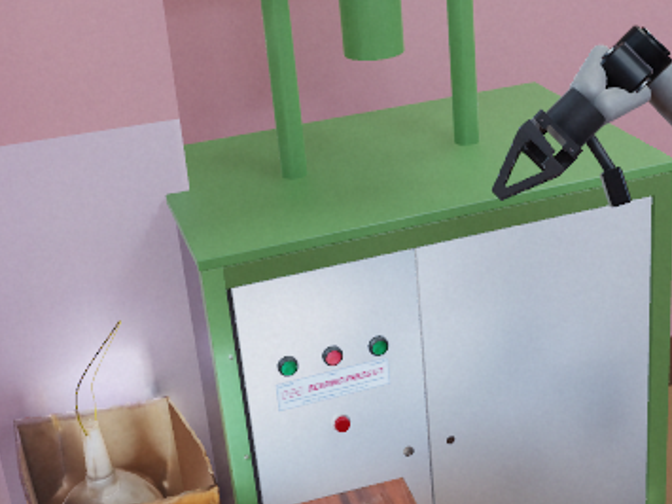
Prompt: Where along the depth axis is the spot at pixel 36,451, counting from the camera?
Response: 2.14 meters

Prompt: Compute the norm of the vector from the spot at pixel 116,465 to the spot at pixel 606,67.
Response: 1.32 meters

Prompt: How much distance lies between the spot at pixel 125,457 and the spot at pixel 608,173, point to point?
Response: 1.26 meters

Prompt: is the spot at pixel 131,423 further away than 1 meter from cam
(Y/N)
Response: Y

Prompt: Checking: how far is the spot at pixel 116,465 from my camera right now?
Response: 2.18 meters

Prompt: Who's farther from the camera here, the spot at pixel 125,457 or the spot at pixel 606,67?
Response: the spot at pixel 125,457

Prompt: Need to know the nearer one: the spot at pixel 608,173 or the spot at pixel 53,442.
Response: the spot at pixel 608,173

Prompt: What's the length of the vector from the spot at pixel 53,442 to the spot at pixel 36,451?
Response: 0.04 meters

